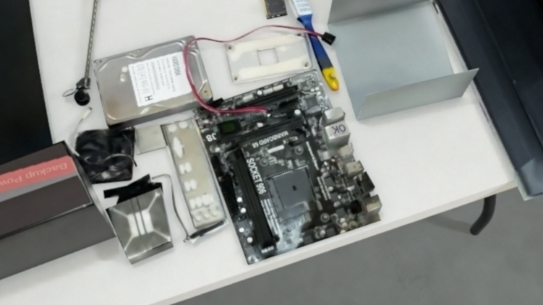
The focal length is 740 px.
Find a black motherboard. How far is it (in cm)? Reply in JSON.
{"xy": [284, 173], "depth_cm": 96.4}
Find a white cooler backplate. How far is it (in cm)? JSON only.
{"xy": [240, 52], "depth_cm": 102.6}
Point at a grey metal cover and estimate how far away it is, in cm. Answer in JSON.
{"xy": [390, 28], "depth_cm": 101.7}
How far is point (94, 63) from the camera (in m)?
1.023
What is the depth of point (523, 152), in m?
0.949
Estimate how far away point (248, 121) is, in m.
0.995
